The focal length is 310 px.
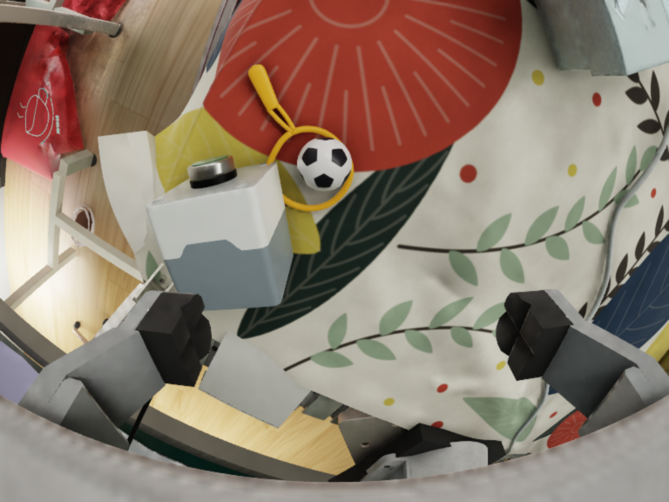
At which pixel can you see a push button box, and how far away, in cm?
(246, 233), 15.8 cm

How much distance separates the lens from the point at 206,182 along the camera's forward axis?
16.3 centimetres

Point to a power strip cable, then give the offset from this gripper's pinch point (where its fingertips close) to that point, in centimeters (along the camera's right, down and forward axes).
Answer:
(614, 220), offset (26.4, -4.6, 13.9)

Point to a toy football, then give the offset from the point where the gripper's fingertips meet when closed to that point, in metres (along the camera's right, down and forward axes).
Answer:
(332,164), offset (-0.007, -0.066, 0.101)

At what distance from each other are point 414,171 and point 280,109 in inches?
3.95

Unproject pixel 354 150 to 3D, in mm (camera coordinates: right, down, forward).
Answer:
(14, -68, 205)

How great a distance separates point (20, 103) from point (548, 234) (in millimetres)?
1601

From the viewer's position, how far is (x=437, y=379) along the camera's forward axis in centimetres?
29.4

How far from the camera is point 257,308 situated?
26.5 centimetres

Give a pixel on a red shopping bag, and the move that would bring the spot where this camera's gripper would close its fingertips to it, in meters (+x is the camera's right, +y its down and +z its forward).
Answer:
(50, 93), offset (-1.040, -0.588, 0.623)

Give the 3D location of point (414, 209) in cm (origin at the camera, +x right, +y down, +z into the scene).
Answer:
(5.9, -3.0, 22.4)

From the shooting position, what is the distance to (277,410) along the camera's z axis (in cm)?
29.7

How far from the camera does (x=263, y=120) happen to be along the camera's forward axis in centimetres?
19.3

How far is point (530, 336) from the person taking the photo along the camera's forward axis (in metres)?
0.061

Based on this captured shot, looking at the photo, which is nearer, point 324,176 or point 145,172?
point 324,176

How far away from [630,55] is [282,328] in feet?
1.103

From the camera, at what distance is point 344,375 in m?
0.288

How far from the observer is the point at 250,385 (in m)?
0.288

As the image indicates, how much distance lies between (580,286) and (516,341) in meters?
0.285

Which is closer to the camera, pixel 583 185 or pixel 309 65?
pixel 309 65

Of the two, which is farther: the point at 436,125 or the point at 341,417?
the point at 341,417
